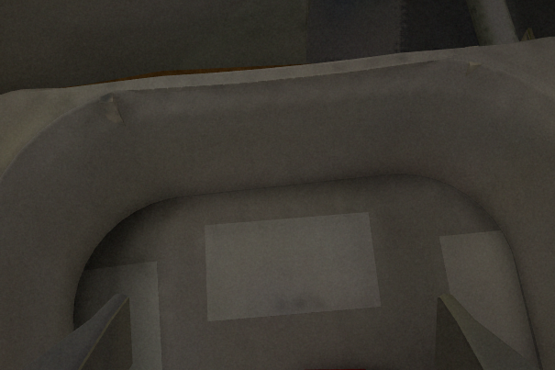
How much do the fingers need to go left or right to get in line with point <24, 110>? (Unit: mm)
left 116 millimeters
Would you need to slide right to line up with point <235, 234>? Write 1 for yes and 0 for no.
0
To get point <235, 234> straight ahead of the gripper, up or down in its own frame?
down
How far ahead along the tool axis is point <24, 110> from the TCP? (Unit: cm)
13.4 centimeters
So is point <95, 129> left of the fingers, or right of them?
left
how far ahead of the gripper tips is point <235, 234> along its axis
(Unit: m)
0.197 meters
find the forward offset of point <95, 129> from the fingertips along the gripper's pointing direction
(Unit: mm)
150 millimeters
